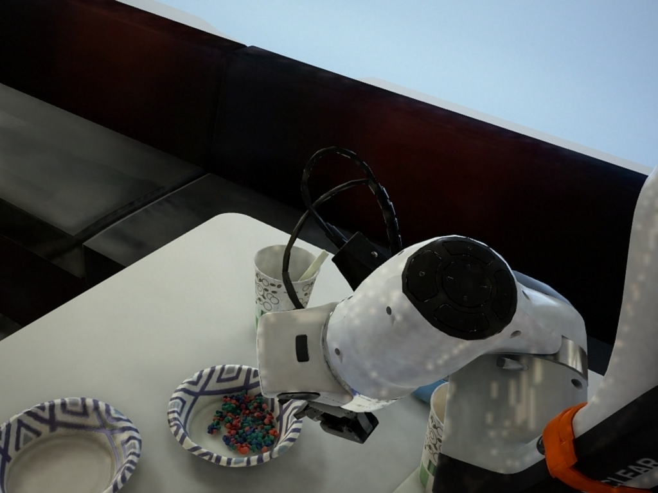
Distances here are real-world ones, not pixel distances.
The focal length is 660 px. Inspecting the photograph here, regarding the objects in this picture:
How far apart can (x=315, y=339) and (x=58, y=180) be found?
133.9cm

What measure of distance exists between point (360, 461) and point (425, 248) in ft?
1.37

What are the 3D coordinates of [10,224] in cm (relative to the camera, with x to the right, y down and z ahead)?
(-76.5, -5.2, 159.6)

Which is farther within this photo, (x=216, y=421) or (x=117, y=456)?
(x=216, y=421)

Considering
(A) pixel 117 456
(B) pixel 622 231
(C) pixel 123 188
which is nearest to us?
(A) pixel 117 456

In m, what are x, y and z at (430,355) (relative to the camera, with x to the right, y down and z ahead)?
(0.062, 0.066, 0.405)

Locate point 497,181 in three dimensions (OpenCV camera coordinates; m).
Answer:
(0.369, -0.143, 1.454)

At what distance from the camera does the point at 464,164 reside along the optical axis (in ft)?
4.85

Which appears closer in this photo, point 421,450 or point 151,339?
point 421,450

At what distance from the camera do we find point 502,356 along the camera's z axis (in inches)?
17.42

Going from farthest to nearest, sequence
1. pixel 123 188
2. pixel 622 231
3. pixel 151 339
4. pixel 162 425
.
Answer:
pixel 123 188
pixel 622 231
pixel 151 339
pixel 162 425

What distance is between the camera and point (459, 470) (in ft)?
1.37

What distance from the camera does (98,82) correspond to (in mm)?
1909

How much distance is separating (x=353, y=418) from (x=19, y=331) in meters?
0.47

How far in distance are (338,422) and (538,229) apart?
928mm

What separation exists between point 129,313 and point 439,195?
84.3 cm

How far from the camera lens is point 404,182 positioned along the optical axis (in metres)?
1.56

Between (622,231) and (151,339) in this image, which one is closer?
(151,339)

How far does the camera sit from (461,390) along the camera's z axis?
452mm

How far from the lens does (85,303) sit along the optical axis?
0.90 metres

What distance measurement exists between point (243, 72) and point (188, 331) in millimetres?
964

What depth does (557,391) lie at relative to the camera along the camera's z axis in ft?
1.41

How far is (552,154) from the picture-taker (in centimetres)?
142.5
